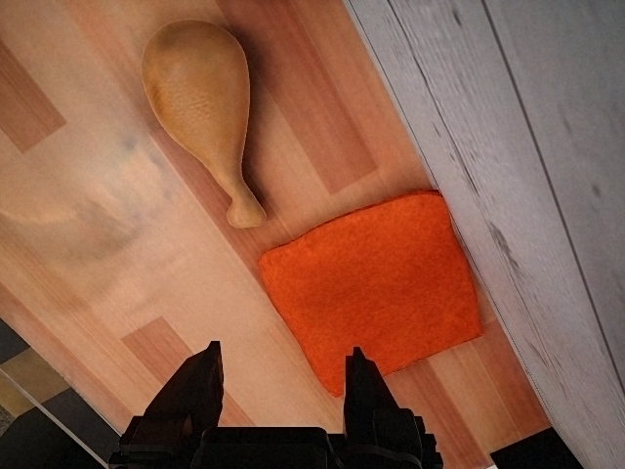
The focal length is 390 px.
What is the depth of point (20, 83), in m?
0.18
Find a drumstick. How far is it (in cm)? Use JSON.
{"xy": [182, 57], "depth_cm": 15.2}
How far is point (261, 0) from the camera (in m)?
0.17
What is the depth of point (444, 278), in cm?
21.8
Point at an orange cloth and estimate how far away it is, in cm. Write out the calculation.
Position in the image: (354, 289)
Edges: (289, 328), (463, 253)
Apparent size = sqrt((463 - 289)^2 + (328 - 253)^2) = 189 px
Actual size: about 10.5 cm
Depth = focal length * actual size / apparent size = 390 * 10.5 / 189 = 21.7 cm
